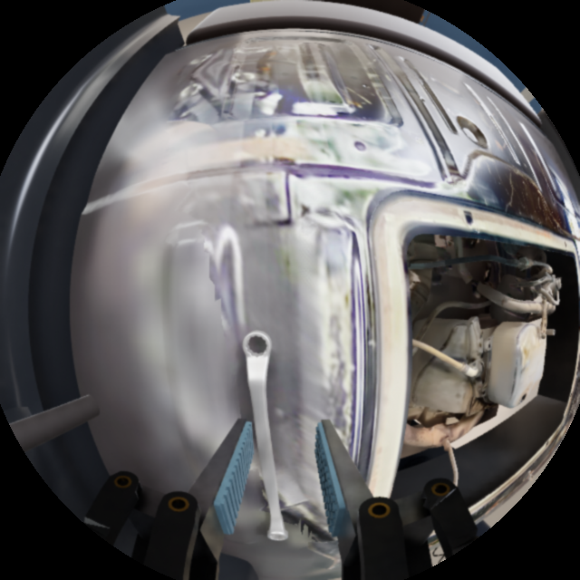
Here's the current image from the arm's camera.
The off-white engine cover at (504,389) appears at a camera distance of 8.5 in.
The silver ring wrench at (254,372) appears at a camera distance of 5.0 in.
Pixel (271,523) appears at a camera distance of 4.6 in.
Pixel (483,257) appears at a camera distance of 8.9 in.
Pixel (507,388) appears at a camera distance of 8.2 in.
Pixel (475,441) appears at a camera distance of 14.5 in.
